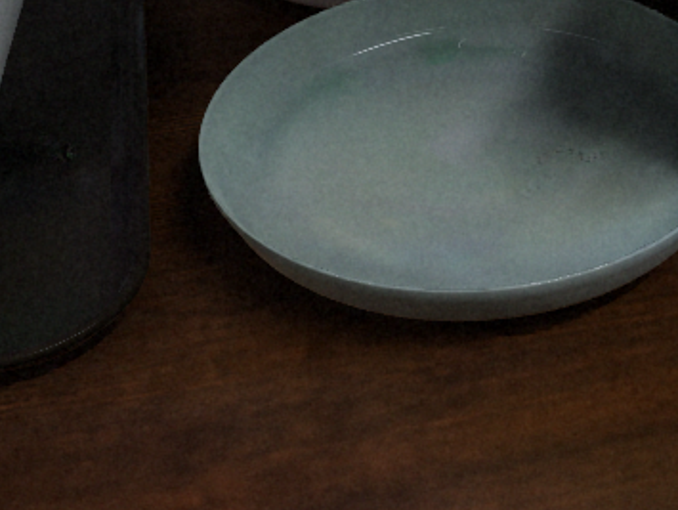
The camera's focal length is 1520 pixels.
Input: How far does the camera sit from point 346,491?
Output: About 430 millimeters from the camera.
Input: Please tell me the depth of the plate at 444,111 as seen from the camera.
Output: 550 millimeters, roughly.
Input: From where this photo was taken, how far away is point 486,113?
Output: 547 millimeters or so.
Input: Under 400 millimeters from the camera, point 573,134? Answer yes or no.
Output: No.
